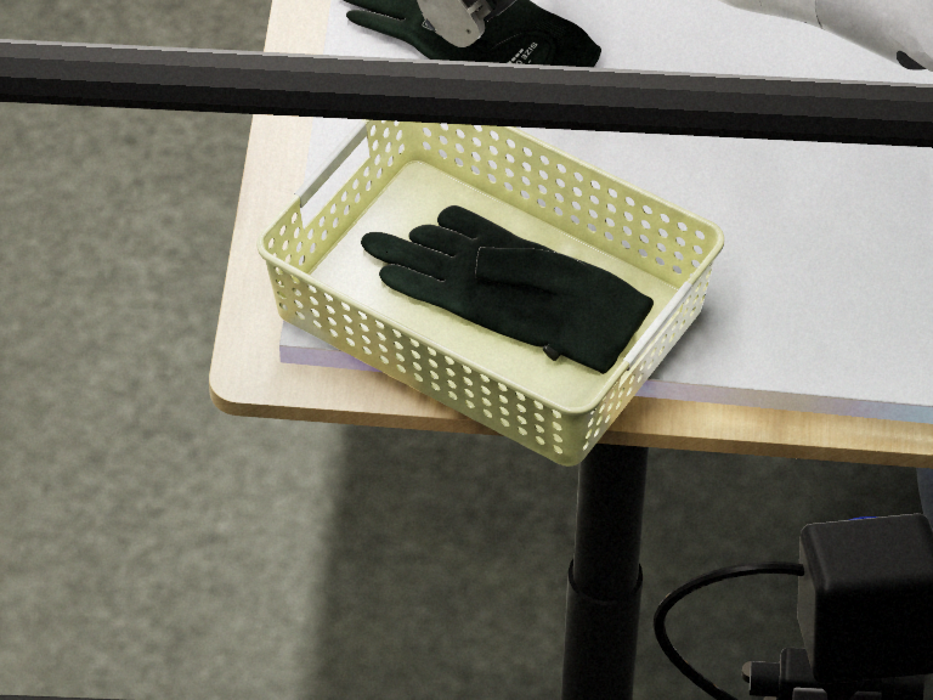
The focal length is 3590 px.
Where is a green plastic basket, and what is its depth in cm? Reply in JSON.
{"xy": [553, 408], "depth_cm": 249.3}
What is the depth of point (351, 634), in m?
3.223
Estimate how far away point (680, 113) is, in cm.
134.3
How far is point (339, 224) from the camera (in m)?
2.677
